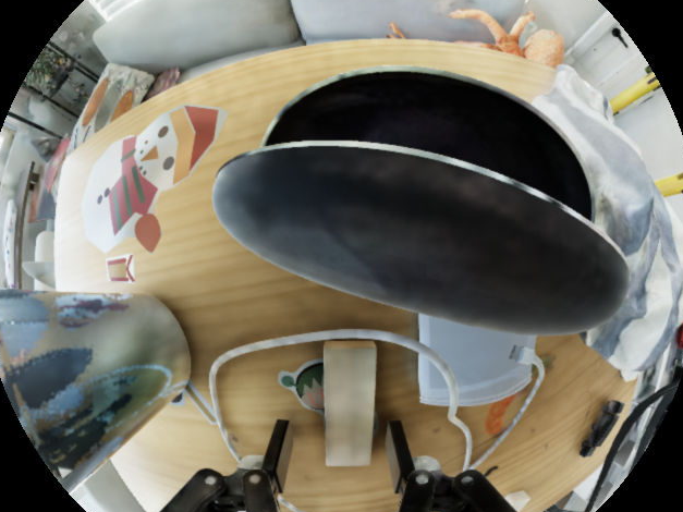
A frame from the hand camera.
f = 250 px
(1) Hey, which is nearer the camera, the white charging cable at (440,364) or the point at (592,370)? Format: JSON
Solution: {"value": "white charging cable at (440,364)"}
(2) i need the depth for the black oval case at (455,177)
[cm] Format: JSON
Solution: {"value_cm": 3.3}
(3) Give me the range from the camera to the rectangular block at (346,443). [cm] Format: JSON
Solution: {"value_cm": 10.5}
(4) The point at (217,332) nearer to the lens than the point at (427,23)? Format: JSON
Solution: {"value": true}
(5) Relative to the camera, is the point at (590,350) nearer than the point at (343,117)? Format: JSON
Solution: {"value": false}
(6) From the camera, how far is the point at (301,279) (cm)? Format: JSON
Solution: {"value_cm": 12.3}
